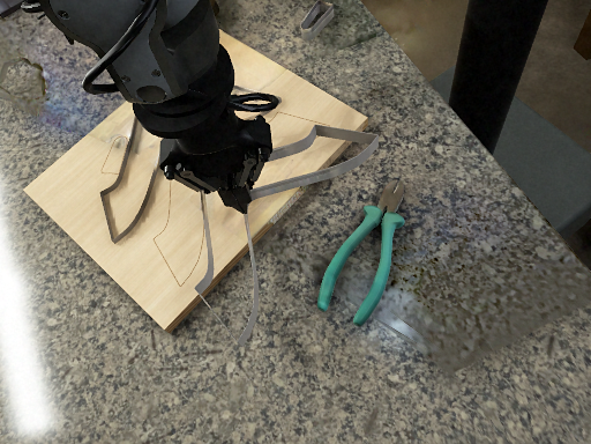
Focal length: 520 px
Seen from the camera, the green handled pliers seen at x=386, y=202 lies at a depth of 556 mm.
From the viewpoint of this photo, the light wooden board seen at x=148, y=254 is 566 mm away.
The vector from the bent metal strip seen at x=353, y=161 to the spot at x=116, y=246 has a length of 277 mm.
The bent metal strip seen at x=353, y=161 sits 533 mm from the camera.
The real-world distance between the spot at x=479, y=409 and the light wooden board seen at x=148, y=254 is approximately 365 mm.
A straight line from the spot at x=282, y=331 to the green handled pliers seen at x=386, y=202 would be 173 mm long.
